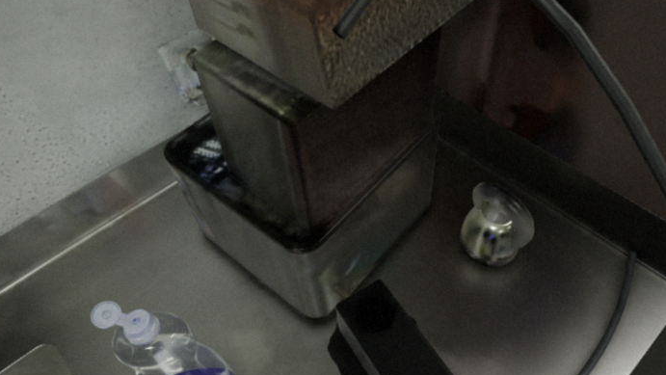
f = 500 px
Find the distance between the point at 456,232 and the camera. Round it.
0.82 meters

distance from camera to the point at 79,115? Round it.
0.74 meters

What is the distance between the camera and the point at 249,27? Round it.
0.48 meters

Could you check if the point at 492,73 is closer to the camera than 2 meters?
Yes

